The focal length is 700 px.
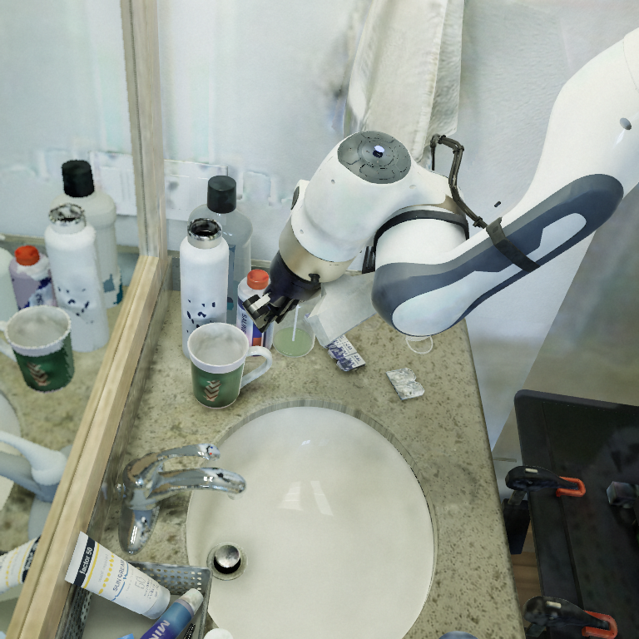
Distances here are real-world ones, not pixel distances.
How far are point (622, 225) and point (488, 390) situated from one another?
0.428 metres

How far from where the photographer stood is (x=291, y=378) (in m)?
1.152

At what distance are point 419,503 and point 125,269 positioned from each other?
550 mm

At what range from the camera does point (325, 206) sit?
0.698m

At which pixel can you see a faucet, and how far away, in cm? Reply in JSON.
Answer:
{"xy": [134, 510], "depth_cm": 92.3}

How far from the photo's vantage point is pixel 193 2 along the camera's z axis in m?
0.954

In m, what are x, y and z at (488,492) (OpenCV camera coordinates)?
(0.250, 0.256, 1.030)

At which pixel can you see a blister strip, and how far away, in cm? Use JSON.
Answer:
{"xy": [340, 350], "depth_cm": 119.5}

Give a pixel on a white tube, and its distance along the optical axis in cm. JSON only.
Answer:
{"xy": [116, 579], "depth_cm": 79.0}

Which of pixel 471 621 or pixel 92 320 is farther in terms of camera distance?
pixel 471 621

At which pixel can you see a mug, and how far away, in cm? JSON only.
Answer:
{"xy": [220, 389], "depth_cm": 104.7}

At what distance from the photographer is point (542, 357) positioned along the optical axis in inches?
58.12

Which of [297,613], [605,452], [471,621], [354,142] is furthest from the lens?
[605,452]

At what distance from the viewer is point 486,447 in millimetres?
1093

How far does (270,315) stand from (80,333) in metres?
0.245

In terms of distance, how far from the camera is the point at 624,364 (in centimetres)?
148.4

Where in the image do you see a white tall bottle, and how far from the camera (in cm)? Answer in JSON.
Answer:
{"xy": [209, 262], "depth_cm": 100.7}

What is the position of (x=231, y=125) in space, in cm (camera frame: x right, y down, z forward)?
(-13.5, -29.9, 107.6)

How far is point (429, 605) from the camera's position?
0.892m

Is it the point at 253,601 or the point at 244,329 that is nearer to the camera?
the point at 253,601

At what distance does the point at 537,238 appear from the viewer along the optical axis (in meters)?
0.614

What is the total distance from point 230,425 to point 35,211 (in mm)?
540
